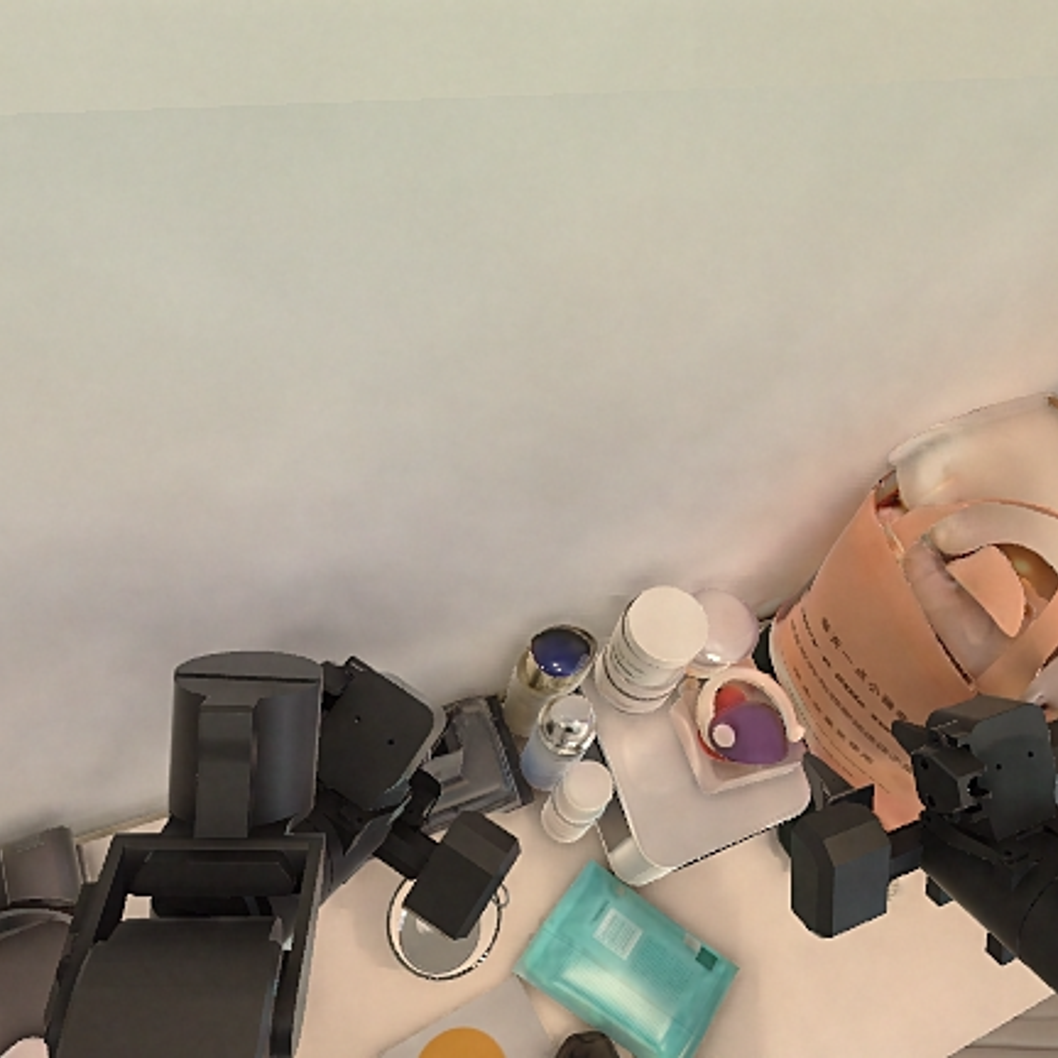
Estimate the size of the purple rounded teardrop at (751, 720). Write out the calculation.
True size ≈ 8.1 cm
Endpoints: (704, 685), (788, 748)
Size in the image = √((788 - 704)² + (748 - 685)²) = 105 px
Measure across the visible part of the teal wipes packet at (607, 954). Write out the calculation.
True size ≈ 15.4 cm
Endpoints: (549, 913), (710, 1026)
Size in the image = √((710 - 549)² + (1026 - 913)²) = 197 px
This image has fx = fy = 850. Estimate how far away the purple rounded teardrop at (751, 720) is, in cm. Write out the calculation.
Distance from the camera = focal length · true size / size in the image = 850 · 8.1 / 105 = 65.6 cm
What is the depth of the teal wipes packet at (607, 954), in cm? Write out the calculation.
Distance from the camera = focal length · true size / size in the image = 850 · 15.4 / 197 = 66.4 cm
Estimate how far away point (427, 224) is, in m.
0.282
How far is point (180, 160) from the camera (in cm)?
23.1
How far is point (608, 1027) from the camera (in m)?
0.660
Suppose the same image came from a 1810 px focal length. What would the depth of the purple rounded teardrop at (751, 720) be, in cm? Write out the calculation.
Distance from the camera = focal length · true size / size in the image = 1810 · 8.1 / 105 = 139.6 cm
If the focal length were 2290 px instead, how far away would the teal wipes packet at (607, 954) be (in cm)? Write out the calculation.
Distance from the camera = focal length · true size / size in the image = 2290 · 15.4 / 197 = 179.0 cm
